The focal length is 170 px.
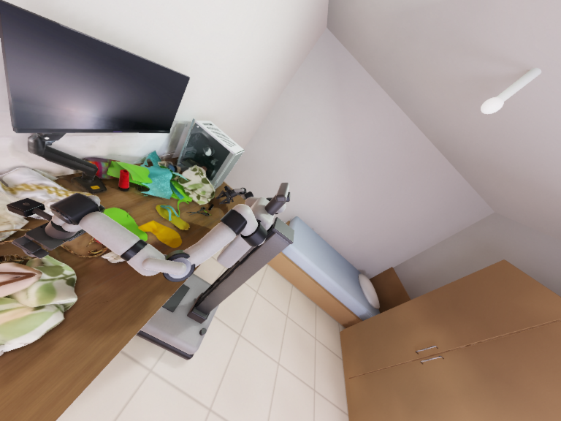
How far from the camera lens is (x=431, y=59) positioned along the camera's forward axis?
1261 millimetres

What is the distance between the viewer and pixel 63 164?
2.338ft

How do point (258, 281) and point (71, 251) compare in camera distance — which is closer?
point (71, 251)

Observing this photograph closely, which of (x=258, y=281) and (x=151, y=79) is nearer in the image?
(x=151, y=79)

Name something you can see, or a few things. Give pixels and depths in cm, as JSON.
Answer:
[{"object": "black monitor", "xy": [94, 77], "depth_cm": 54.9}, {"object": "folded green sheet", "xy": [135, 177], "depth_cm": 93.3}, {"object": "white computer case", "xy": [204, 137], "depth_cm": 120.1}, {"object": "leaf print cloth", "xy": [27, 310], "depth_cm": 46.8}]

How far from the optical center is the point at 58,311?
521 mm

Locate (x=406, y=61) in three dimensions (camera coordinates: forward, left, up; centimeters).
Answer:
(147.1, -109.1, 128.7)

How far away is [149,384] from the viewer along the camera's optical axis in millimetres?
1036

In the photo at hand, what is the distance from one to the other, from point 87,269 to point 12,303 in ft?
0.596

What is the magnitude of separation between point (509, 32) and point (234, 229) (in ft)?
5.151

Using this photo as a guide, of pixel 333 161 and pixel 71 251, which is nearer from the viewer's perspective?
pixel 71 251

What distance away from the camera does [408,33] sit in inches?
48.63

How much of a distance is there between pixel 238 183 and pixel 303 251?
167.2 centimetres

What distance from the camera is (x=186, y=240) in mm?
991

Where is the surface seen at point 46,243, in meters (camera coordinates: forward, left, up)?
(0.451, 0.622, -0.086)

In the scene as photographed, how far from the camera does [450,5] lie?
908mm

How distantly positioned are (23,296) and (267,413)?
168.9 cm

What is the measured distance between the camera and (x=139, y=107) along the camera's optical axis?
73.7 centimetres
